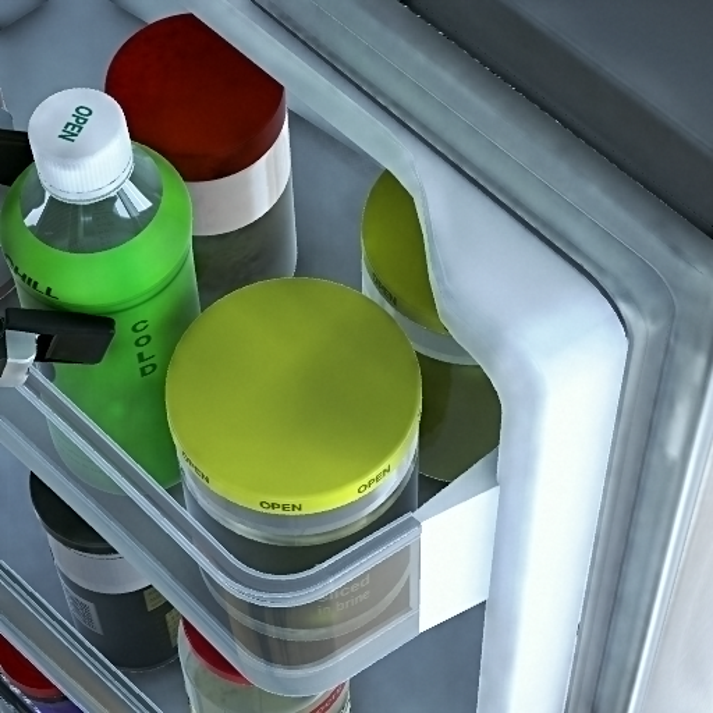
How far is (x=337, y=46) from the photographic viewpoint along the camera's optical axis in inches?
27.52

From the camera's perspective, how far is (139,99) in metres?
0.787

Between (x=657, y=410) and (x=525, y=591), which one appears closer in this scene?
(x=657, y=410)

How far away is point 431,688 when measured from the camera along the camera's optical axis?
1.115 metres

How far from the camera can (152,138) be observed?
2.553 ft

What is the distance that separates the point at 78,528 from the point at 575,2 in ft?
1.426

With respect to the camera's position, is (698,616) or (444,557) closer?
(444,557)

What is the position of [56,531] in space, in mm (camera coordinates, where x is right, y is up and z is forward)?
(-135, -79, 981)

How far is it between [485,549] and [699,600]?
0.473 ft

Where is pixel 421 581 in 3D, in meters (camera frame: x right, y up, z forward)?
(0.023, -0.080, 0.779)

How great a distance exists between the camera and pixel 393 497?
0.740 meters

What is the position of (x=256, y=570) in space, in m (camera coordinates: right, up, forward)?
(-0.035, -0.074, 0.758)

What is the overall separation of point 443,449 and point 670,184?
0.209m

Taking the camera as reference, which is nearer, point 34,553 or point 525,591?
point 525,591

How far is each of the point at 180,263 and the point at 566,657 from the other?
0.266 m

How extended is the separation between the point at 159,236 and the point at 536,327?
13.3 centimetres

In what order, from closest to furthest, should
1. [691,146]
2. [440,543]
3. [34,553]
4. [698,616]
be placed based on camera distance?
[691,146] → [440,543] → [698,616] → [34,553]

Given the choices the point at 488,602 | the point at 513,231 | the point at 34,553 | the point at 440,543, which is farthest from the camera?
the point at 34,553

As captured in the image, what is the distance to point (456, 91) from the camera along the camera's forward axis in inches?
26.28

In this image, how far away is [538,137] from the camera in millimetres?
655

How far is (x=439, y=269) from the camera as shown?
0.678 metres

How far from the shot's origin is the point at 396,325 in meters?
0.735
